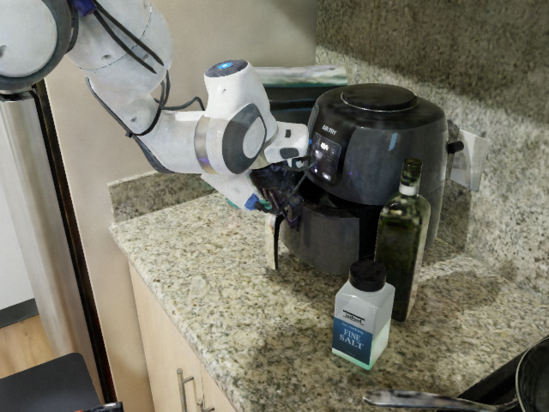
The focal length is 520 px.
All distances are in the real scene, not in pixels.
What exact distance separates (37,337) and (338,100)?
1781mm

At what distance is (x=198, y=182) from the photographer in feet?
4.338

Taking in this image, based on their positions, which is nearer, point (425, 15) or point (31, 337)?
point (425, 15)

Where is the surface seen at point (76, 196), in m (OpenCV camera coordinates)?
(-0.442, -0.022, 1.173)

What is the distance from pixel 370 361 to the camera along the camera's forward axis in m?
0.849

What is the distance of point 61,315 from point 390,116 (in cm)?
94.7

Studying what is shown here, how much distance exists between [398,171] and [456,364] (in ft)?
1.134

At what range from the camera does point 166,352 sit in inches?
49.16

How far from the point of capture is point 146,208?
126.9 cm

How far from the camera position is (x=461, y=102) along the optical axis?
3.390 ft

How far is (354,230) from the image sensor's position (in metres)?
0.974

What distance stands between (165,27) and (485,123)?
0.670 meters

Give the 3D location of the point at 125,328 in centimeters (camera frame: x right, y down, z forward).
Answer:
(-40.1, 33.0, 141.5)

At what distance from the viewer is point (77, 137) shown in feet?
3.666

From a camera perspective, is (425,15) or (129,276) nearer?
(425,15)

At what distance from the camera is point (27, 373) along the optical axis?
99.9 cm

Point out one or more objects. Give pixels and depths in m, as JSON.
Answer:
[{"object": "dark green glass bottle", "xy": [396, 217], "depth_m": 0.856}]

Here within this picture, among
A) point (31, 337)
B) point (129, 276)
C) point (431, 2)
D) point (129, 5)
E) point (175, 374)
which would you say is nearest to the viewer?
point (129, 5)
